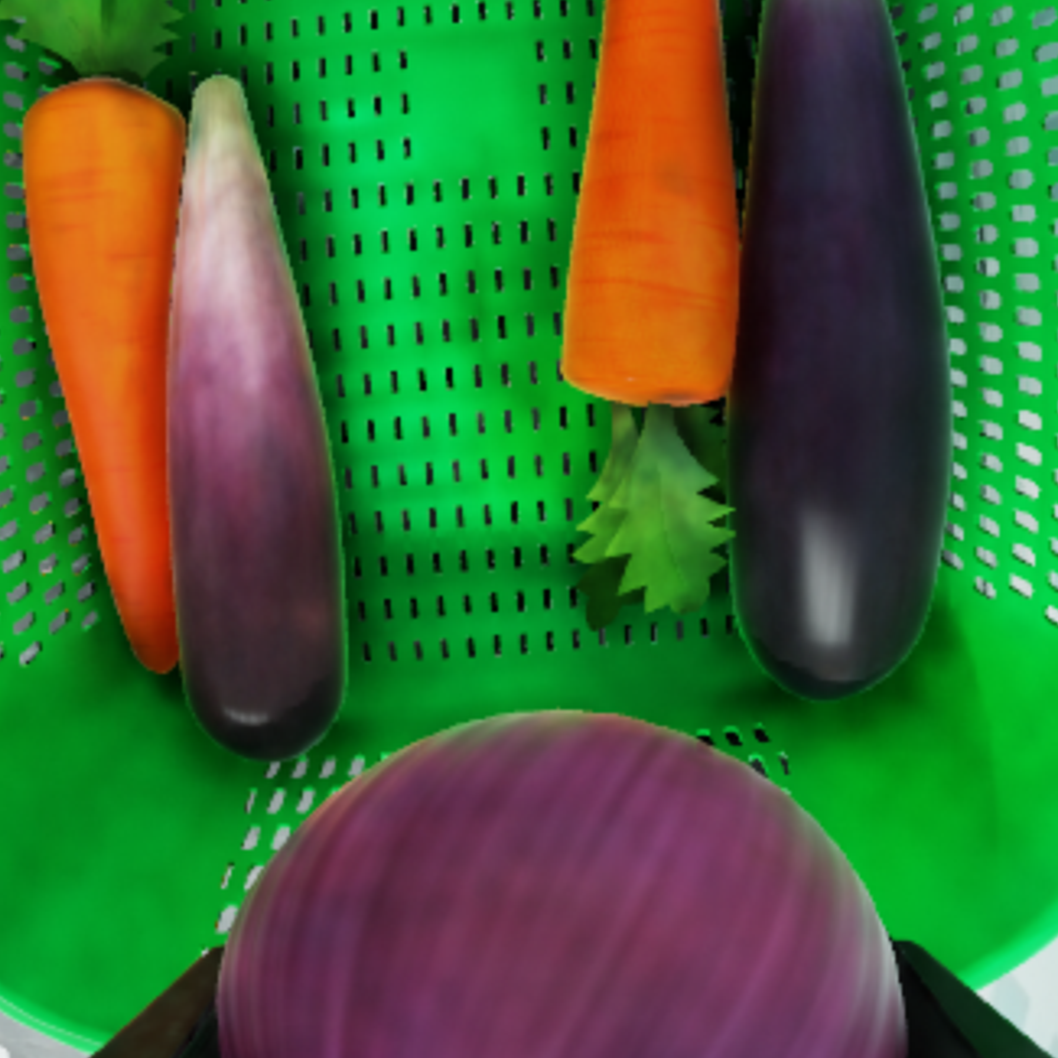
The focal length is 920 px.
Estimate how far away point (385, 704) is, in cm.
22.6
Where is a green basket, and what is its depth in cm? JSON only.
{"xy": [948, 818], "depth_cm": 17.0}
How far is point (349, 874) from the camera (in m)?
0.068
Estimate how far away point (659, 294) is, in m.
0.179
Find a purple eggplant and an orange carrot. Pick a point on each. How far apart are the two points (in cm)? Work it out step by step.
Purple eggplant: at (278, 708), depth ≈ 18.6 cm
Orange carrot: at (649, 203), depth ≈ 18.0 cm
Gap across the image ≈ 13.1 cm
Depth gap = 18.6 − 18.0 = 0.6 cm
Total distance = √(gap across the image² + depth gap²) = √(13.1² + 0.6²) = 13.1 cm
